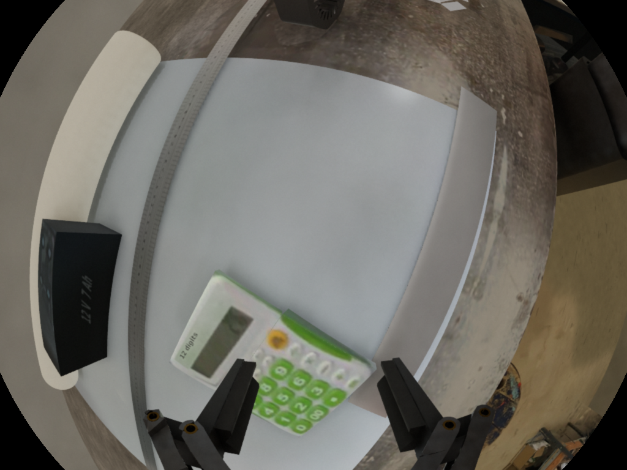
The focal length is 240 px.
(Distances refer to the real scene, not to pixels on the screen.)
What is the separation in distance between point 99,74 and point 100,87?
19 millimetres

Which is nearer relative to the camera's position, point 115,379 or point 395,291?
point 395,291

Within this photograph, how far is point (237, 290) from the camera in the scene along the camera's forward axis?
16.3cm

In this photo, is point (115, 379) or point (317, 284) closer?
point (317, 284)

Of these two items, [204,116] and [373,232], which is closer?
[373,232]

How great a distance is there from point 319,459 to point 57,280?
35.1 centimetres

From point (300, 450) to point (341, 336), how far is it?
16.2cm

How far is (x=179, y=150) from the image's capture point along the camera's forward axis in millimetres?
209

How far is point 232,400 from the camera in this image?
0.090m

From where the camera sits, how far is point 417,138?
7.15 inches

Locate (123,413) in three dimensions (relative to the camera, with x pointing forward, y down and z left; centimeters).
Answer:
(22.9, 31.2, 33.2)

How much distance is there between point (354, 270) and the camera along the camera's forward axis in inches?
7.35

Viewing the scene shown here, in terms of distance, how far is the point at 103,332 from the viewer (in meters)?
0.219

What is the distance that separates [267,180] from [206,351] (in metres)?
0.156

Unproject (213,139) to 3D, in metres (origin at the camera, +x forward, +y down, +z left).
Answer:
(0.208, -0.095, 0.100)

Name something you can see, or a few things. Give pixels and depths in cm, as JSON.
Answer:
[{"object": "long light grey strip", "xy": [427, 309], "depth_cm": 17.4}, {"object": "black battery", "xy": [82, 263], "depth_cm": 17.2}, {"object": "long steel ruler", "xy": [138, 399], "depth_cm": 21.6}]

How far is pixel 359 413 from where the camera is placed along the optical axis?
0.595 feet

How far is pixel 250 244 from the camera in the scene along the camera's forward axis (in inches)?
7.84
